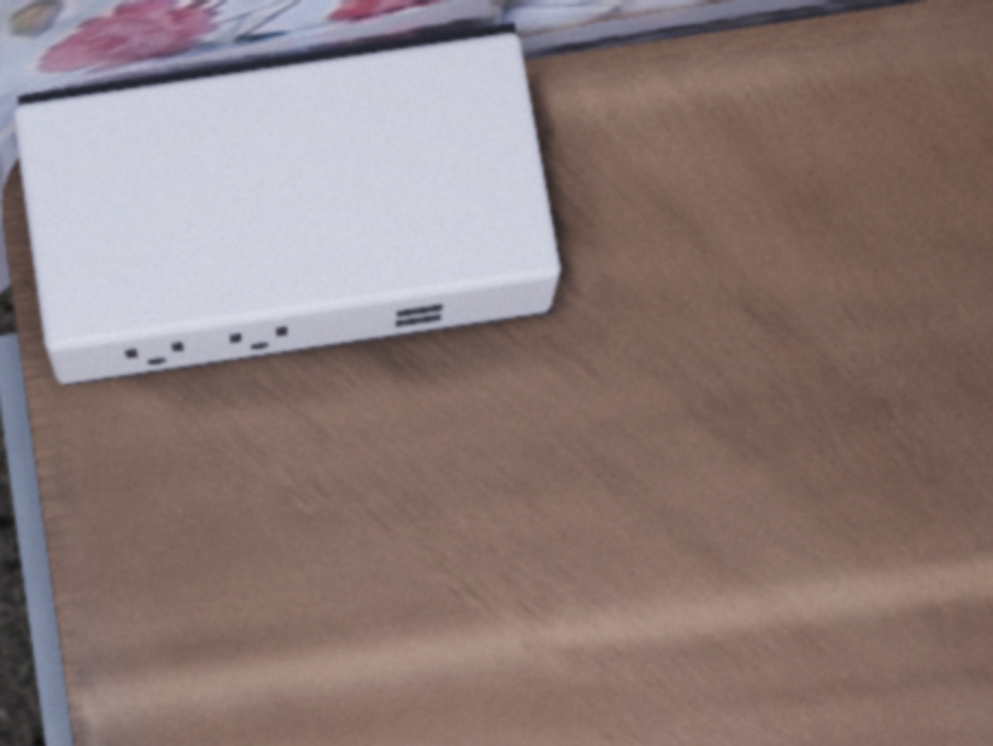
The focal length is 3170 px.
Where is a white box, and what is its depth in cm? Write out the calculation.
Position in the image: (327, 244)
Edge pixels: (31, 242), (541, 166)
Span in the image = sqrt((541 - 31)^2 + (242 - 166)^2) = 516 px
True span ≈ 14.1 cm
Depth = focal length * true span / span in the image = 3170 * 14.1 / 516 = 86.6 cm
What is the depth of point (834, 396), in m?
0.897
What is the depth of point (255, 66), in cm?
87.6
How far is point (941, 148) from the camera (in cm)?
91.3
